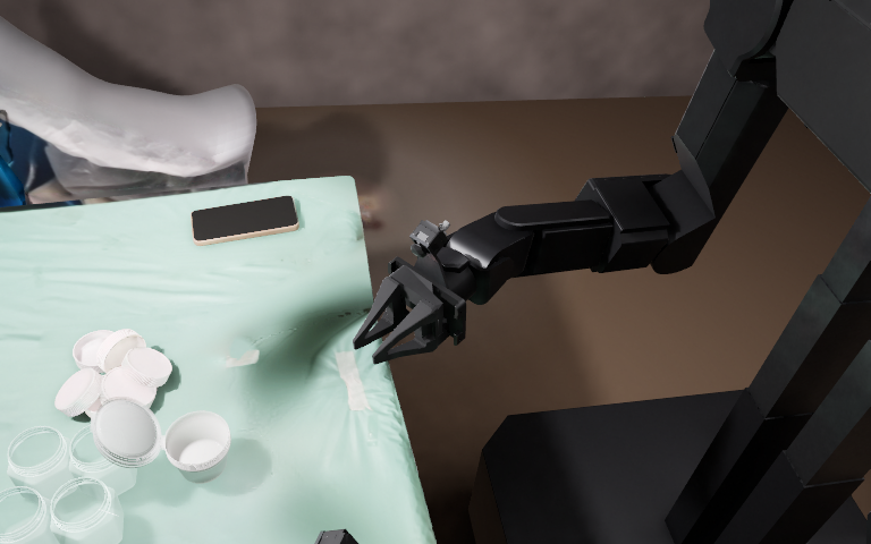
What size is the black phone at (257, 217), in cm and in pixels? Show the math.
True size ≈ 15.7 cm
Opposite edges: (191, 228), (296, 212)
Size in the image = √((296 - 191)² + (228 - 212)²) = 106 px
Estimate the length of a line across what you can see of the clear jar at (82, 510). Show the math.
True size ≈ 7.1 cm
Opposite edges: (49, 510), (122, 510)
Size in the image = 122 - 49 = 73 px
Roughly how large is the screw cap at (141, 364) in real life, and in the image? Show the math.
True size ≈ 5.6 cm
Opposite edges: (124, 356), (167, 377)
Size in the image = √((167 - 124)² + (377 - 356)²) = 48 px
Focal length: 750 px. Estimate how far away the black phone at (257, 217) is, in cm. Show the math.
Depth = focal length · true size / size in the image = 750 · 15.7 / 106 = 111.1 cm
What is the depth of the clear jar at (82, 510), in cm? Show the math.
Depth = focal length · true size / size in the image = 750 · 7.1 / 73 = 72.9 cm
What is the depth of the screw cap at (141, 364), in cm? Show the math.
Depth = focal length · true size / size in the image = 750 · 5.6 / 48 = 87.5 cm
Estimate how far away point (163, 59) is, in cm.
222.5
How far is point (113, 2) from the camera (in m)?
2.084
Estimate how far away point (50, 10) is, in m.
2.067
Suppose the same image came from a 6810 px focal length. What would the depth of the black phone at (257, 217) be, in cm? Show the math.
Depth = focal length · true size / size in the image = 6810 · 15.7 / 106 = 1008.7 cm
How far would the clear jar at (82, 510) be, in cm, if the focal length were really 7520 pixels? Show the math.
Depth = focal length · true size / size in the image = 7520 · 7.1 / 73 = 731.4 cm
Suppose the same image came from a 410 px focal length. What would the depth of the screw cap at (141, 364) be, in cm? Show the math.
Depth = focal length · true size / size in the image = 410 · 5.6 / 48 = 47.8 cm
